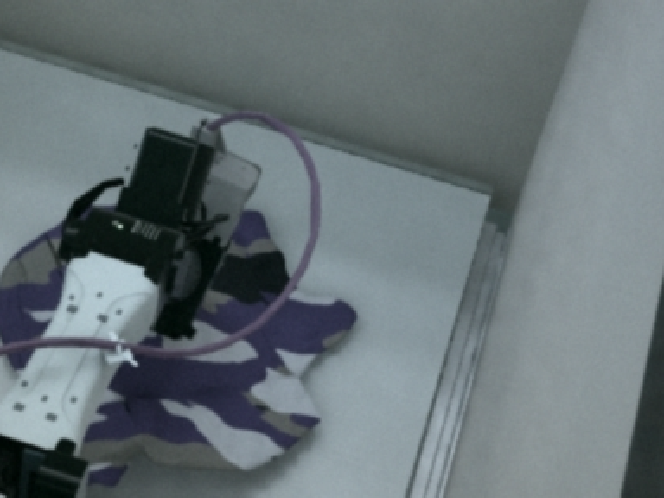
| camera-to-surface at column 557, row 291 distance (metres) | 0.87 |
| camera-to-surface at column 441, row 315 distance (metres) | 1.54 |
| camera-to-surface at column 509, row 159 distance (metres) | 1.62 |
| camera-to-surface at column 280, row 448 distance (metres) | 1.41 |
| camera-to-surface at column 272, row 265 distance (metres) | 1.52 |
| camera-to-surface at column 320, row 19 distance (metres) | 1.52 |
